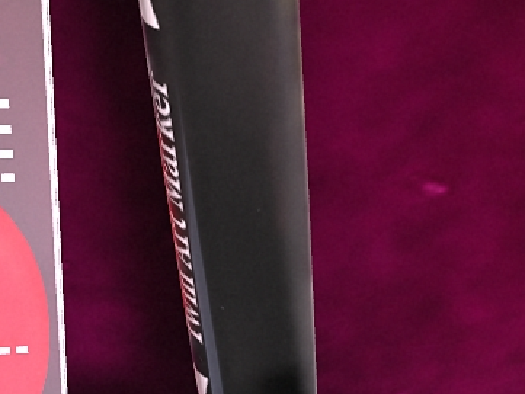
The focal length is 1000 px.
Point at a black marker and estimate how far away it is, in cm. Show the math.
Position in the image: (214, 63)
Edges: (167, 195), (308, 188)
Size in the image = √((308 - 167)² + (195 - 188)²) = 141 px
Physical size ≈ 1.4 cm
Depth = focal length × physical size / size in the image = 1000 × 1.4 / 141 = 9.9 cm
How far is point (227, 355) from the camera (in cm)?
11.3
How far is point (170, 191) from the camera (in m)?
0.10
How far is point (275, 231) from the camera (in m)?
0.10
